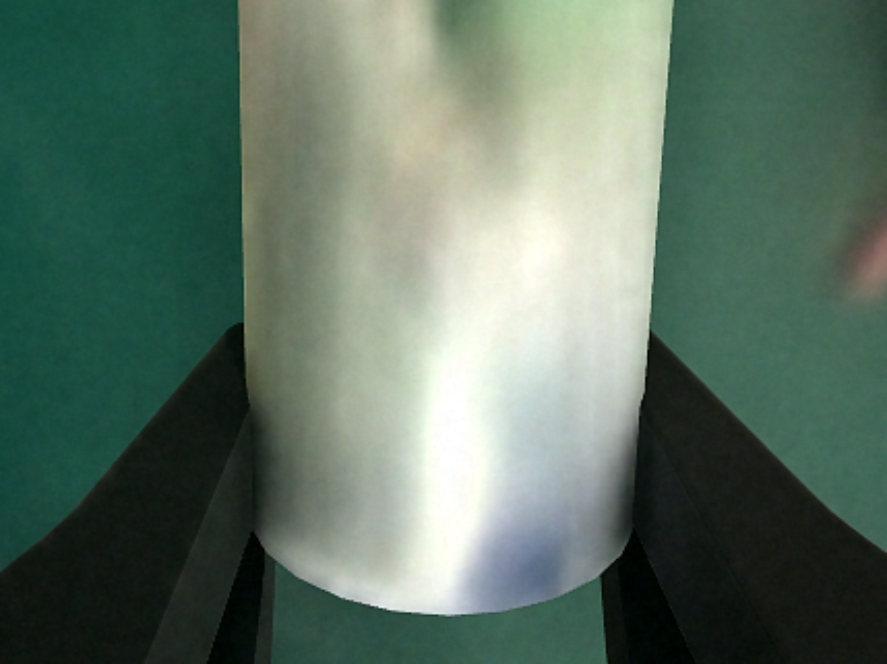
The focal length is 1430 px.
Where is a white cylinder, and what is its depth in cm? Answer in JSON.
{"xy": [424, 5], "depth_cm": 7.5}
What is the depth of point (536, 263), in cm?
8.1
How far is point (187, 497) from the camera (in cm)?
7.9
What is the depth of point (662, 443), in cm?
8.7
